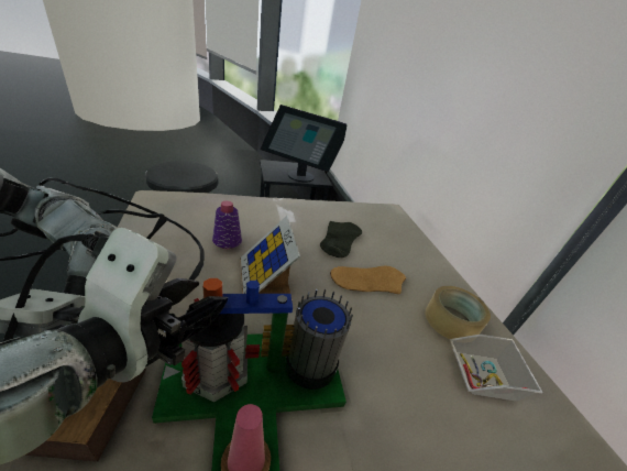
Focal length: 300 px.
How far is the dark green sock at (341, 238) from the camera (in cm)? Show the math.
Actual size ≈ 7.2 cm
Edge pixels: (326, 232), (351, 243)
Size in pixels = √((351 − 326)² + (243 − 232)²) = 27 px
Distance from the camera = focal length × actual size ÷ size in pixels = 300 × 7.2 ÷ 27 = 80.0 cm
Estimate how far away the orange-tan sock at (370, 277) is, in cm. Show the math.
Actual size ≈ 17.1 cm
Edge pixels: (331, 275), (404, 280)
Size in pixels = √((404 − 331)² + (280 − 275)²) = 73 px
Distance from the camera = focal length × actual size ÷ size in pixels = 300 × 17.1 ÷ 73 = 70.3 cm
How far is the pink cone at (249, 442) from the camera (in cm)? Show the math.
Actual size ≈ 3.2 cm
Edge pixels: (231, 442), (264, 442)
Size in pixels = 264 − 231 = 33 px
Distance from the camera = focal length × actual size ÷ size in pixels = 300 × 3.2 ÷ 33 = 29.1 cm
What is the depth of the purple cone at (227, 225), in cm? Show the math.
Actual size ≈ 10.4 cm
Edge pixels: (227, 200), (227, 248)
Size in pixels = 248 − 200 = 48 px
Distance from the camera = focal length × actual size ÷ size in pixels = 300 × 10.4 ÷ 48 = 65.0 cm
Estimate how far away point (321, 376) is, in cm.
42.5
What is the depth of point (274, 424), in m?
0.389
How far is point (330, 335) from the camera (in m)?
0.376
